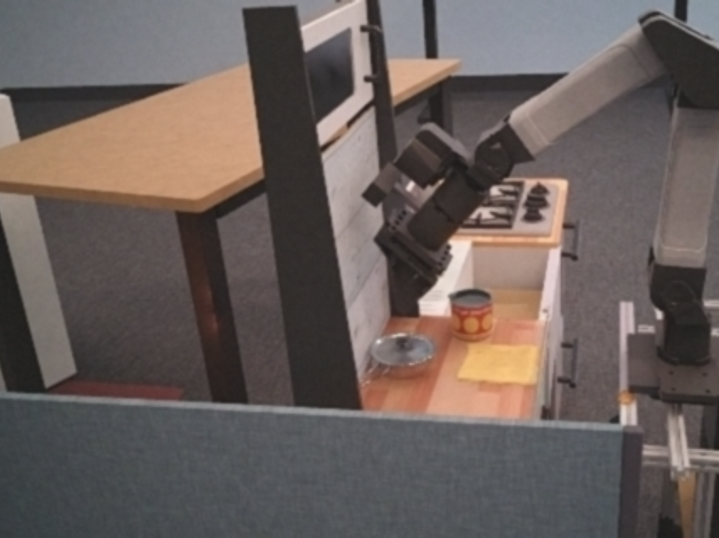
Relative to the camera, the yellow cloth at (x=490, y=362) sits at a depth of 1.21 m.
The distance from the camera to the surface at (x=372, y=110) is 1.23 m.
Along the camera's viewing axis, the silver container at (x=401, y=375) is 1.18 m out.
Comparing how far the surface at (x=149, y=155) and the surface at (x=128, y=427) are from the camera, the farther is the surface at (x=149, y=155).
Judging by eye, the surface at (x=93, y=316) is 2.72 m from the camera.
